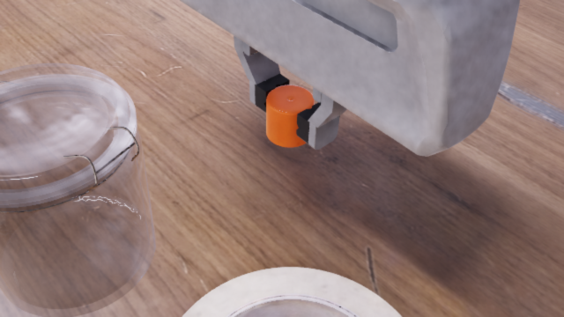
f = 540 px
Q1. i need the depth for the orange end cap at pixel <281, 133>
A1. Approximately 11.7 inches.

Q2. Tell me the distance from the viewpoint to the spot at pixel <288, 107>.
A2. It's about 11.4 inches away.

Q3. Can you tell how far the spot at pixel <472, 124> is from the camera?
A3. Around 8.5 inches.

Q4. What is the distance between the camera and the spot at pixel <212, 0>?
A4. Somewhere near 11.1 inches.

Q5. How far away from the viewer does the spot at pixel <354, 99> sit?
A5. The camera is 9.1 inches from the spot at pixel <354, 99>.

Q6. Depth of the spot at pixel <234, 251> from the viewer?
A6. It's roughly 11.4 inches from the lens.

